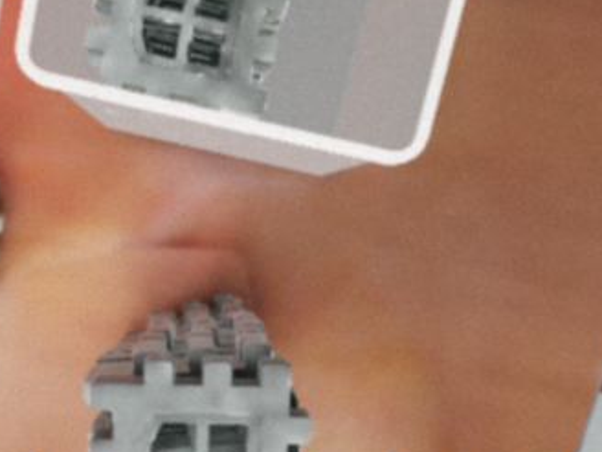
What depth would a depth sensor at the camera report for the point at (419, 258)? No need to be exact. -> Roughly 22 centimeters from the viewpoint.
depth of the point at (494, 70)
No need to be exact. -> Estimated at 23 centimeters.
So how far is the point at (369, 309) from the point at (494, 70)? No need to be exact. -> Estimated: 11 centimeters.
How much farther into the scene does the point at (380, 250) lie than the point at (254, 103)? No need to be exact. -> Around 7 centimeters deeper.
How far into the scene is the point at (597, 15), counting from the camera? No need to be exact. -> 23 centimeters, roughly.
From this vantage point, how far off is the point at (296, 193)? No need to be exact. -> The point at (296, 193) sits about 21 centimeters away.
